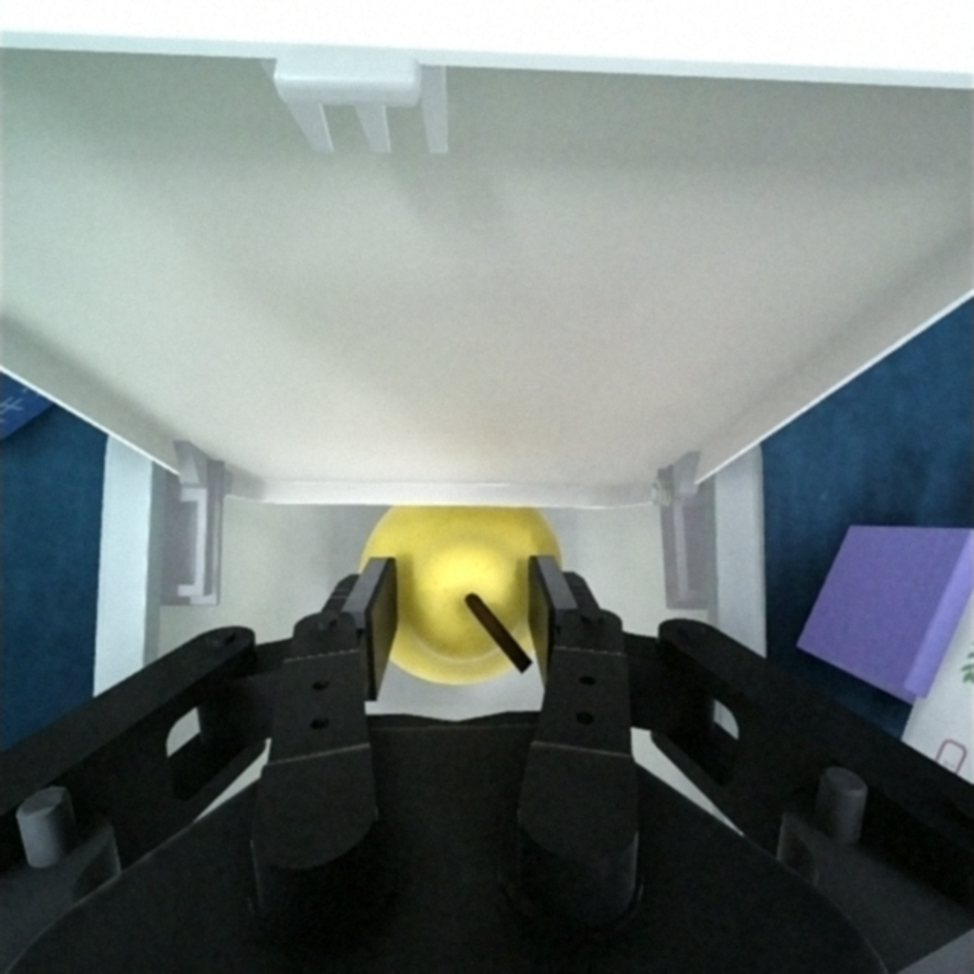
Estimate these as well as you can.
Operator: Estimate the sideways and vertical offset of the purple holder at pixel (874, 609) from the gripper's line of sight. [centimetres] No need to be exact.
Robot: Right by 19 cm, down by 5 cm.
Operator: Report the distance the purple holder lies ahead of the fingertips along the gripper's heading. [centimetres] No need to be exact.
Robot: 9 cm.
